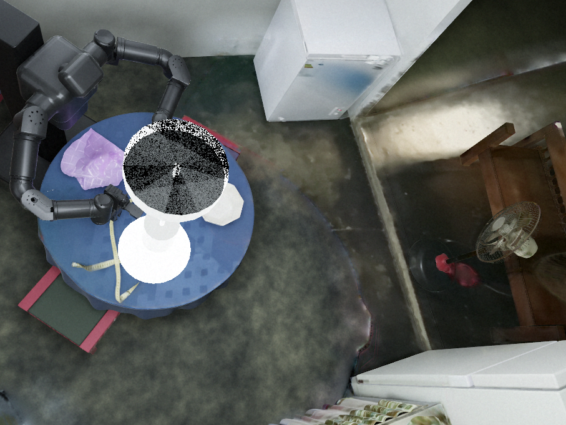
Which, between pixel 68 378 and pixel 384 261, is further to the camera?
pixel 384 261

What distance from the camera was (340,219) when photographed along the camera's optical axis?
344.1cm

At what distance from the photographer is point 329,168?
355.1 centimetres

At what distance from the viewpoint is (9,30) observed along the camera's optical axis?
1.715m

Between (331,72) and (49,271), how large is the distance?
202.0cm

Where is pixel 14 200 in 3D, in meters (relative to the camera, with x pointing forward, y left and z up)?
(2.778, 1.597, 0.074)

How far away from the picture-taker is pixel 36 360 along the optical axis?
2.552 meters

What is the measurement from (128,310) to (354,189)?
78.21 inches

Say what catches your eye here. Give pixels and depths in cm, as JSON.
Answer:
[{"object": "chest freezer lid", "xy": [339, 24], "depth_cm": 292.0}, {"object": "white appliance", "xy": [543, 372], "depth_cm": 169.7}, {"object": "yellow measuring tape", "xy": [103, 264], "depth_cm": 211.4}, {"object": "purple fabric", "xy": [100, 169], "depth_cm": 223.1}]

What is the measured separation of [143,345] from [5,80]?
1588 millimetres

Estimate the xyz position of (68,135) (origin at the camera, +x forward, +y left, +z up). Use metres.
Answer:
(2.690, 1.230, 0.441)

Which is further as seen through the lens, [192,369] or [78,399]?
[192,369]

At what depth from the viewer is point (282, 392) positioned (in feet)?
9.558

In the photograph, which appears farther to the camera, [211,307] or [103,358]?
[211,307]

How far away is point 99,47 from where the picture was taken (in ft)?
6.316

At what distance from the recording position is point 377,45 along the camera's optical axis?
2.980 meters

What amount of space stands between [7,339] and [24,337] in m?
0.079

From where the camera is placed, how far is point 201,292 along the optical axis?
2.216m
